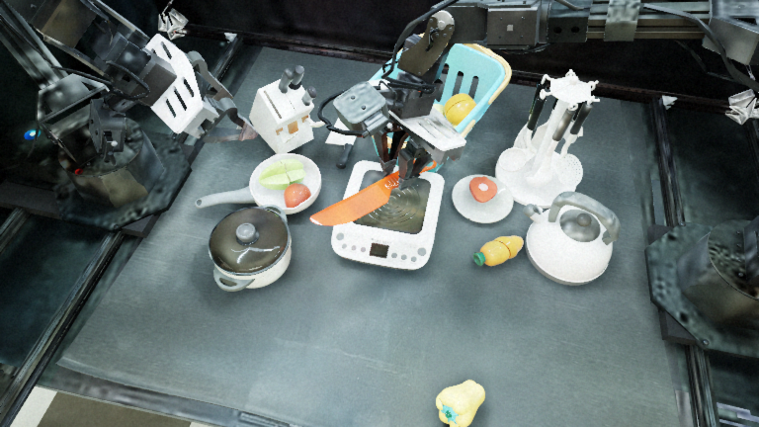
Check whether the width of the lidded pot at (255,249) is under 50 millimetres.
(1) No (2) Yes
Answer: 1
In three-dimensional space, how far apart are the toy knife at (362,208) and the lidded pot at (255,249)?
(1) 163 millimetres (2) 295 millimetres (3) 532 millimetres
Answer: 1
